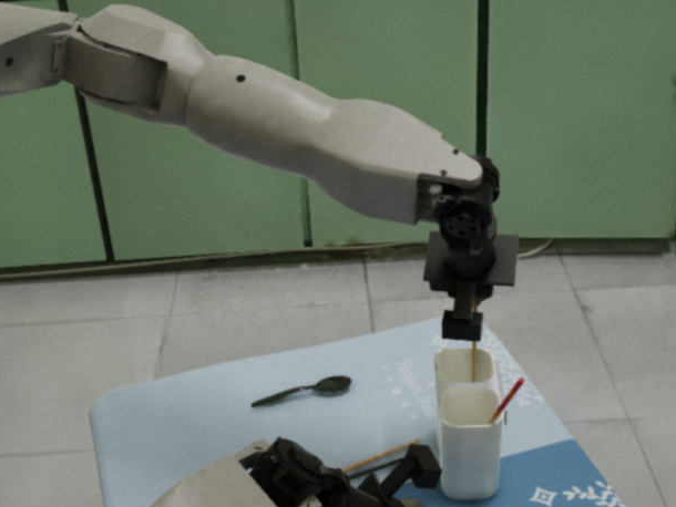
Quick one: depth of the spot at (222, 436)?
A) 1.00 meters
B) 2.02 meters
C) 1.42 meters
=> C)
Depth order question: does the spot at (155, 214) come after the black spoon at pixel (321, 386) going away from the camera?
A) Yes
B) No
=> A)
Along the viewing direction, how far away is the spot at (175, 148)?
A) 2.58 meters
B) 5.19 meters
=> A)
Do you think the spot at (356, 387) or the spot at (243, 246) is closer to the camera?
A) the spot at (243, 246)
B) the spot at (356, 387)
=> B)
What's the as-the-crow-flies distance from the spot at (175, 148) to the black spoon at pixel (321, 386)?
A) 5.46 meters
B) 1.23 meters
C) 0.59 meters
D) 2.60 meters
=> B)
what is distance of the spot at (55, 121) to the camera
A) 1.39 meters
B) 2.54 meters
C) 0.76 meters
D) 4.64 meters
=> B)
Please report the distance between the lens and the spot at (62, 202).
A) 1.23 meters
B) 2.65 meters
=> B)
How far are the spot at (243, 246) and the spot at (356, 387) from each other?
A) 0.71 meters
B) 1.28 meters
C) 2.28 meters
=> B)
